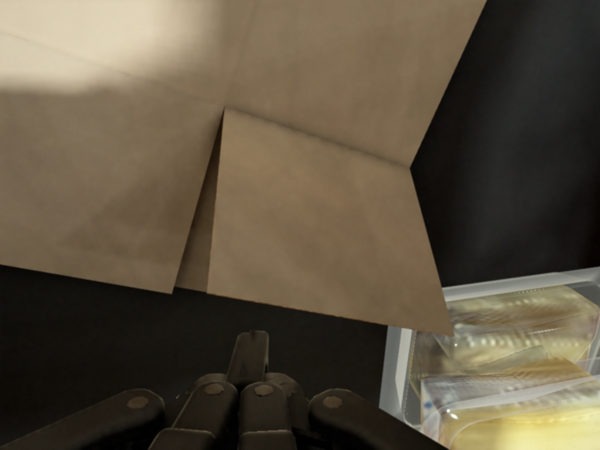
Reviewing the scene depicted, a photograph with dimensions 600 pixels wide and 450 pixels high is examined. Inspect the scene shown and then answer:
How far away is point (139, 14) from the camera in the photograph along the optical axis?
15.1cm

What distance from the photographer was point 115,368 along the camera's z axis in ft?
0.701

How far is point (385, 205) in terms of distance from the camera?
178 mm

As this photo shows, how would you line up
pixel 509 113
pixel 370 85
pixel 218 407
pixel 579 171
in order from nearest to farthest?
pixel 218 407 → pixel 370 85 → pixel 509 113 → pixel 579 171

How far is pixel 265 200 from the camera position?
15.1 cm

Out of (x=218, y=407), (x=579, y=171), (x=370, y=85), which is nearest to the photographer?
(x=218, y=407)

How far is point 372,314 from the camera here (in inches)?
5.60

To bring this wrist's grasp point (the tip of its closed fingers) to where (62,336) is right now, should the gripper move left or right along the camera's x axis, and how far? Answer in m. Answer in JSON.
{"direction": "left", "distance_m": 0.089}

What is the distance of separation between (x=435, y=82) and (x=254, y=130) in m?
0.080

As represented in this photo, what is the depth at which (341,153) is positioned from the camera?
0.186 m

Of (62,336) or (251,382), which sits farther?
(62,336)

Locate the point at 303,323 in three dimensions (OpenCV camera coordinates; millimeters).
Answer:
(2, 51, 230)

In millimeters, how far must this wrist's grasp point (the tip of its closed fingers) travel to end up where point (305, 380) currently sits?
92

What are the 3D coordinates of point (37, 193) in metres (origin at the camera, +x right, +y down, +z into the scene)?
(-0.094, -0.011, 0.160)

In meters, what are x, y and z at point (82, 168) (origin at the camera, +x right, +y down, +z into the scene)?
(-0.079, -0.021, 0.162)

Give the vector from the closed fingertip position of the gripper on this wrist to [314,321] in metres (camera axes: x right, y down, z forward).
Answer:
(0.025, 0.001, 0.066)

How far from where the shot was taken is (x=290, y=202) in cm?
15.6

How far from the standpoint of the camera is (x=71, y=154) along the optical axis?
159mm

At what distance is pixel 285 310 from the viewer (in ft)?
0.734

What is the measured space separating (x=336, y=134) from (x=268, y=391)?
10.9cm

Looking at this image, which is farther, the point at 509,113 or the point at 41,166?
the point at 509,113

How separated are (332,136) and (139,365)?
0.469 feet

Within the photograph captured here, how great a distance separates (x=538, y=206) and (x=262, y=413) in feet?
0.635

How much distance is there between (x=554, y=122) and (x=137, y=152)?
0.192 m

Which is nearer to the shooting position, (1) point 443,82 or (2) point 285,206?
(2) point 285,206

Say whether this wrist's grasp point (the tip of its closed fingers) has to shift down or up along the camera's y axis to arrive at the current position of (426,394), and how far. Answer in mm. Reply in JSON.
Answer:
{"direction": "down", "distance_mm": 23}

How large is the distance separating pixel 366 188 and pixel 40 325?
153mm
